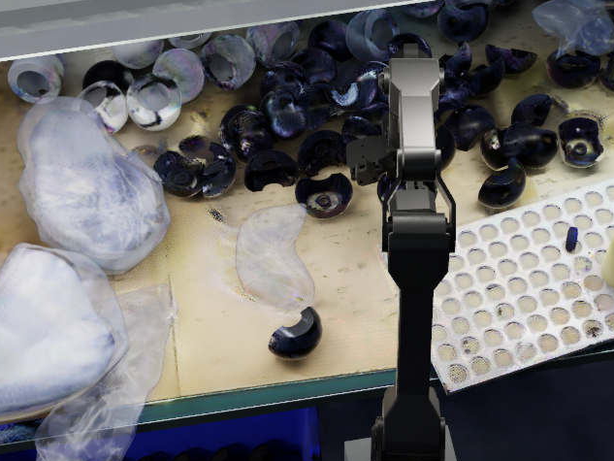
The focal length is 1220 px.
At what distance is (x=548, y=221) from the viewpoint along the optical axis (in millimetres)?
1797

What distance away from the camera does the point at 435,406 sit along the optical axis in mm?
1470

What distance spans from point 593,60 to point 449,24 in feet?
0.776

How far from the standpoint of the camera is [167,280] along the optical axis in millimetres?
1764

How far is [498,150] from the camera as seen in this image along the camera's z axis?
1.799m

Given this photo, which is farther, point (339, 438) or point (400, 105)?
point (339, 438)

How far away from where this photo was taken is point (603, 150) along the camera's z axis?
1.822 metres

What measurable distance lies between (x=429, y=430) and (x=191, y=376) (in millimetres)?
371

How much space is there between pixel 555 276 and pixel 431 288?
0.410 meters

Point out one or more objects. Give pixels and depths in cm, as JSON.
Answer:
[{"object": "large clear bags", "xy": [24, 351], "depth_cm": 158.9}, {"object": "small clear bag", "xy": [268, 249], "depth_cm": 173.4}]

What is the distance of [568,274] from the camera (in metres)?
1.747

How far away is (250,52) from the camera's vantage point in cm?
193.1

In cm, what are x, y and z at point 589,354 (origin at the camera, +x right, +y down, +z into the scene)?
(38.9, 17.1, 168.4)

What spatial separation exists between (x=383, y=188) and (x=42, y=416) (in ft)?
1.882

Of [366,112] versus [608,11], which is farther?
[608,11]

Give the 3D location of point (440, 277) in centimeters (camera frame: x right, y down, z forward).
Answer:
(15.2, 5.3, 138.5)

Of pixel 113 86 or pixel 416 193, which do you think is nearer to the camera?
pixel 416 193

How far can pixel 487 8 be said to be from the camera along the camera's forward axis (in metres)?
2.017
